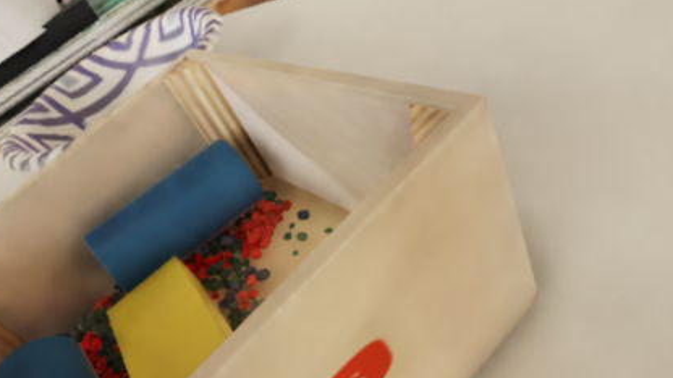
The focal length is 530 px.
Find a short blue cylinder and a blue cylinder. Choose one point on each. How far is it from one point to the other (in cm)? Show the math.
Short blue cylinder: pixel (41, 375), depth ≈ 15.4 cm
Blue cylinder: pixel (156, 218), depth ≈ 18.0 cm
Gap across the image ≈ 5.3 cm
Depth gap = 18.0 − 15.4 = 2.6 cm
Total distance = √(gap across the image² + depth gap²) = √(5.3² + 2.6²) = 5.9 cm
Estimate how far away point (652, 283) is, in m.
0.12
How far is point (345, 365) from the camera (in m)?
0.10
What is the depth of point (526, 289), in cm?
12.9
